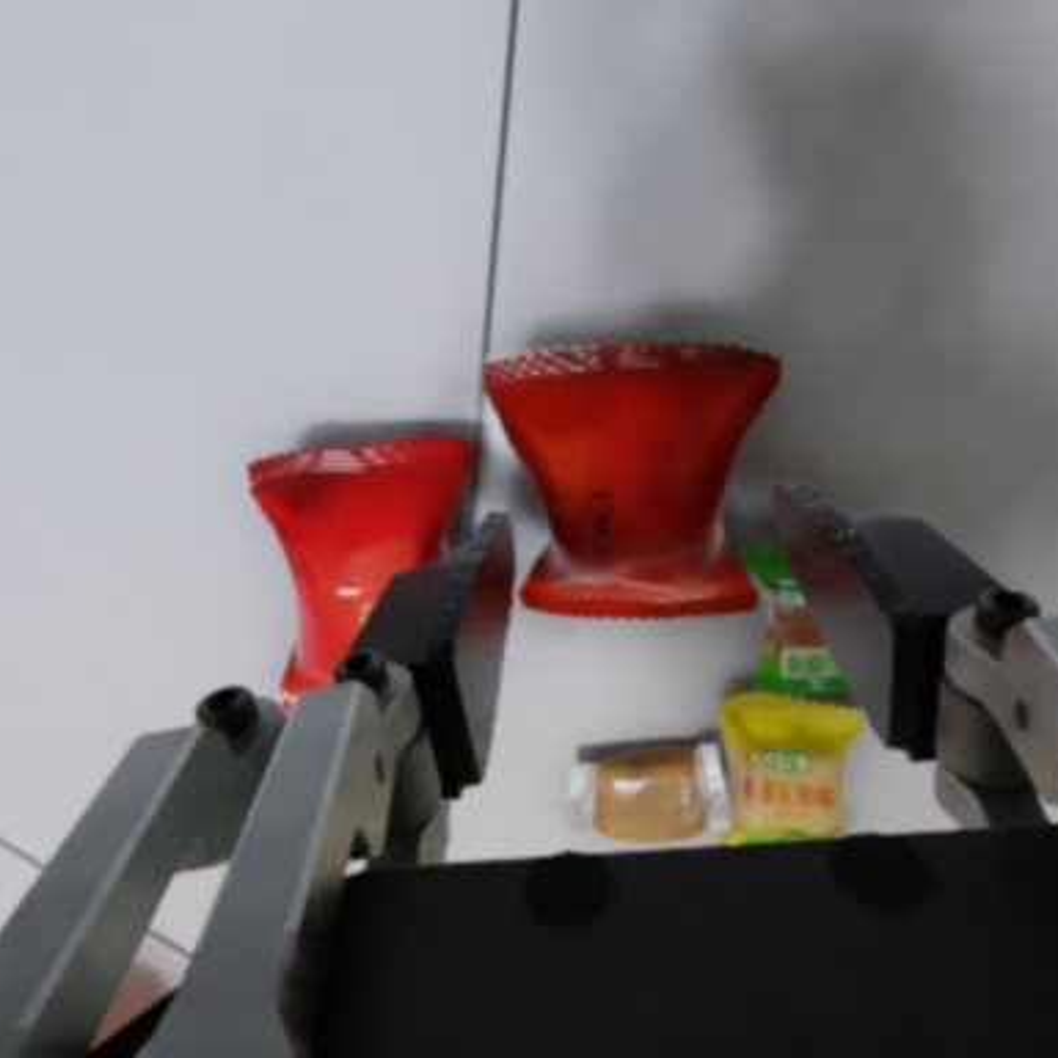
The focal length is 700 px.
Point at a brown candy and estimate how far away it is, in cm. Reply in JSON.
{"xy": [668, 811], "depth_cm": 15.9}
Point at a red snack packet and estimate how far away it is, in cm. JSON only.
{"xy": [613, 552], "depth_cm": 11.9}
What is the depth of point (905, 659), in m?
0.08
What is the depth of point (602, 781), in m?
0.16
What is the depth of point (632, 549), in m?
0.12
